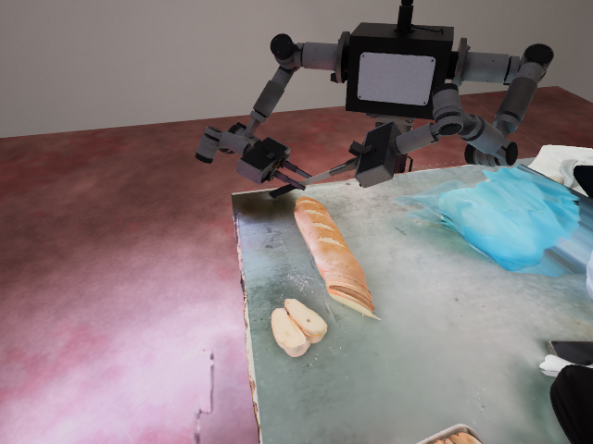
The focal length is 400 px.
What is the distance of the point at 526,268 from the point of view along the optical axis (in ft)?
3.593

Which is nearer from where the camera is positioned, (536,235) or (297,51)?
(536,235)

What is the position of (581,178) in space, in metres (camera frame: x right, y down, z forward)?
(0.812, -0.123, 1.130)

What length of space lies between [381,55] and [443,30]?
0.185 metres

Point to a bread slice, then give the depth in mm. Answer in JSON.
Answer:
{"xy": [298, 314], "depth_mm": 975}

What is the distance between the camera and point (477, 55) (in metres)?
1.147

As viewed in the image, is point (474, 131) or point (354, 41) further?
point (354, 41)

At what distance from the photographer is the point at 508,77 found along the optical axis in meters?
1.139

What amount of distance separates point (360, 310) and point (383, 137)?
1.398 feet

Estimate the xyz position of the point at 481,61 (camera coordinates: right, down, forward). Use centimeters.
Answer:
(53.1, -46.2, 113.9)

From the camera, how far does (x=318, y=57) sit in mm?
1266

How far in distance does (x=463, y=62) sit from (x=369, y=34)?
0.282 metres

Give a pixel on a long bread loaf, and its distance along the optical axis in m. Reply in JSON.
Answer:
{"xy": [332, 252], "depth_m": 1.100}

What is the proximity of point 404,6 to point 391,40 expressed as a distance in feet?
0.355

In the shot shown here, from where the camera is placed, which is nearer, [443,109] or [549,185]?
[443,109]

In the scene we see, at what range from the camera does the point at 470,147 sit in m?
1.052

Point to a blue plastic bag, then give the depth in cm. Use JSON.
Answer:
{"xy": [552, 240], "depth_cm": 105.8}

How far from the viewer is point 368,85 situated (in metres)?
1.218

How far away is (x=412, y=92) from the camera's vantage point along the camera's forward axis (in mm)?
1189

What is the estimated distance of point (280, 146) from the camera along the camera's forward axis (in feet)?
3.758
